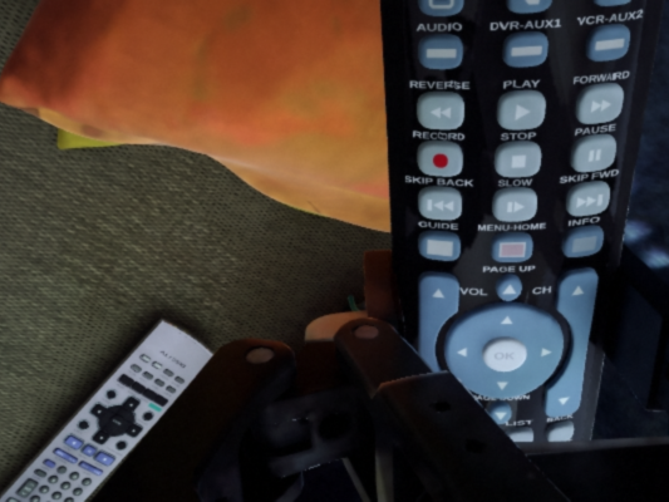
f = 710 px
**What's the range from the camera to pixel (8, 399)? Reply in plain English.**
Roughly 18.5 inches.

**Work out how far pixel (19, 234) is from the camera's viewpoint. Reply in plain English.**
Looks like 17.2 inches.

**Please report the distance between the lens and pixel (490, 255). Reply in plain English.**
About 5.6 inches.

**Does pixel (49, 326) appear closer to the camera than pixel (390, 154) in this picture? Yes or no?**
No

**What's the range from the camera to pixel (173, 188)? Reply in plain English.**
18.3 inches, roughly.

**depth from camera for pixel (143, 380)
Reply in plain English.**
19.0 inches.

